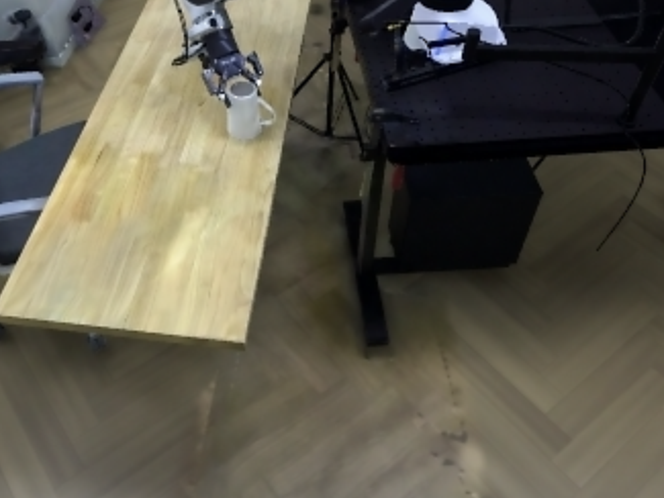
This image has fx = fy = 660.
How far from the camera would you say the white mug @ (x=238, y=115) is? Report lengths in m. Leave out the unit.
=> 1.56
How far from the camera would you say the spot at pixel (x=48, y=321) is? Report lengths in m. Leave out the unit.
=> 1.27
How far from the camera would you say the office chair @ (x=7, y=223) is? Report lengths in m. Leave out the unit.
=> 1.71
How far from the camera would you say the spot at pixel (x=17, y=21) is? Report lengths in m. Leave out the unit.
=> 2.73
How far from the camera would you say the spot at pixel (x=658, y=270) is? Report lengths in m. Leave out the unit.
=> 2.31
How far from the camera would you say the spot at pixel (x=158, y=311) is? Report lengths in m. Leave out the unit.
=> 1.30
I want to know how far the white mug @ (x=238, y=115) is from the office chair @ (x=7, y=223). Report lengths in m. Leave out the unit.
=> 0.71
